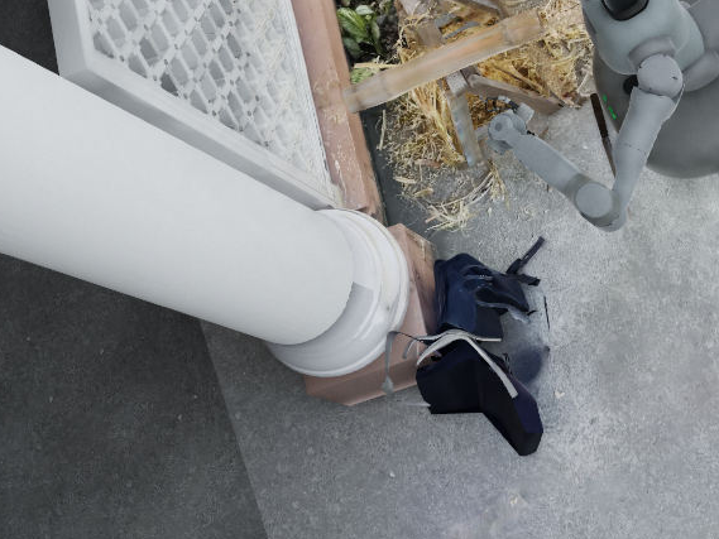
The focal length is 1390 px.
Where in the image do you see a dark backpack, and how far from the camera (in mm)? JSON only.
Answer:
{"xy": [458, 288], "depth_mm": 3882}

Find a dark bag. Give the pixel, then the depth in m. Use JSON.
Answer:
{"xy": [502, 393], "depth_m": 3.944}

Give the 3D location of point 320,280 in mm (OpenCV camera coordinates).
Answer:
(-99, 29, 3531)

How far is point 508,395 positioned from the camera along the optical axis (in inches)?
153.15

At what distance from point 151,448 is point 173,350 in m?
0.335

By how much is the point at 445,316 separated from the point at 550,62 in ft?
3.018

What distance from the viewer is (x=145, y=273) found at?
2.965 m

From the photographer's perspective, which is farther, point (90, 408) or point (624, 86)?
point (90, 408)

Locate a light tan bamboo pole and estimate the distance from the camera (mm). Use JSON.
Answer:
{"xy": [471, 51], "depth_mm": 3839}

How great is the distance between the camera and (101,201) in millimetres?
2693

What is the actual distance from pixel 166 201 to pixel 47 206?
344 mm

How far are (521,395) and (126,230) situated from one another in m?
1.468

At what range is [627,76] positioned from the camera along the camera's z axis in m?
3.927

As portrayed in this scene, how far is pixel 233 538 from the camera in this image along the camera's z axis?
4.454 meters

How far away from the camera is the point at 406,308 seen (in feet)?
12.761

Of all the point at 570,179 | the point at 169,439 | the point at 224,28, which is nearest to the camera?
the point at 570,179

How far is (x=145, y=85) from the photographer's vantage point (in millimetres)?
3219

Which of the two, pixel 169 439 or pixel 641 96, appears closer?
pixel 641 96

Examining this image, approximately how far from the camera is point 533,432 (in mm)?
3848

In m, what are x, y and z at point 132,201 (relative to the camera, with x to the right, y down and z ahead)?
(-0.453, -0.136, 2.772)
